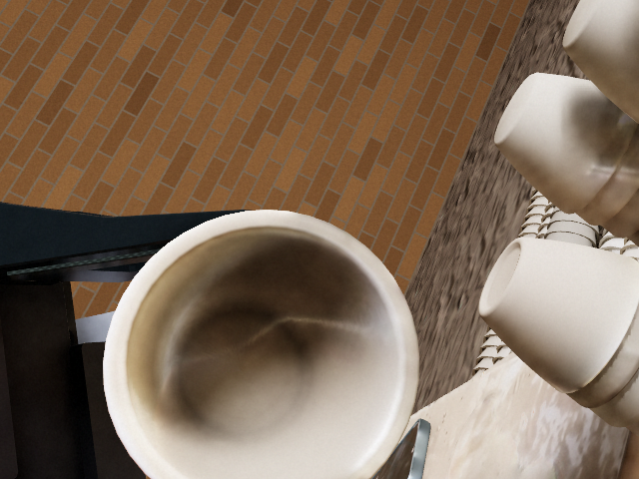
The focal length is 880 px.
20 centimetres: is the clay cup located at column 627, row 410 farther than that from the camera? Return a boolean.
True
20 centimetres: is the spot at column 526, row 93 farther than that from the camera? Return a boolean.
True
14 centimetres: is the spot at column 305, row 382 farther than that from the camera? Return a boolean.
True
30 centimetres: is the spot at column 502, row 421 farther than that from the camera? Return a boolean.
True
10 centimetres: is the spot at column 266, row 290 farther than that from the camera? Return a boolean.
True
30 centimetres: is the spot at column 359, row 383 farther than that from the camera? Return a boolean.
False
